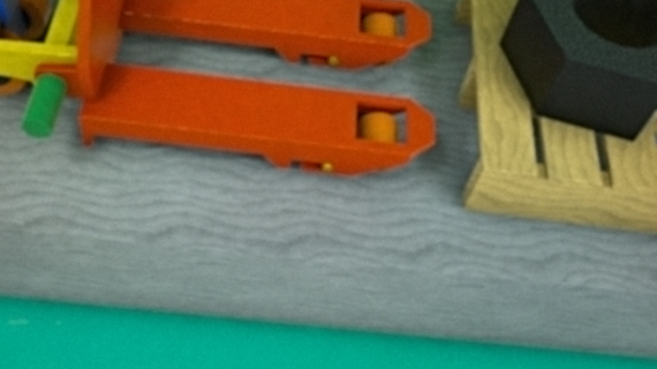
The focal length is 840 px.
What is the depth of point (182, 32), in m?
0.461
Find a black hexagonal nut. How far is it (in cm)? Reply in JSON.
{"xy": [568, 58], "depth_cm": 38.6}
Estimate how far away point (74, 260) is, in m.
0.419
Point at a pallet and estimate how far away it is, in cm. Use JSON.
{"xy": [491, 82], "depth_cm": 43.2}
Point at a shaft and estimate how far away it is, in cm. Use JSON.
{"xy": [34, 120], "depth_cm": 38.1}
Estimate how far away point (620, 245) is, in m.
0.424
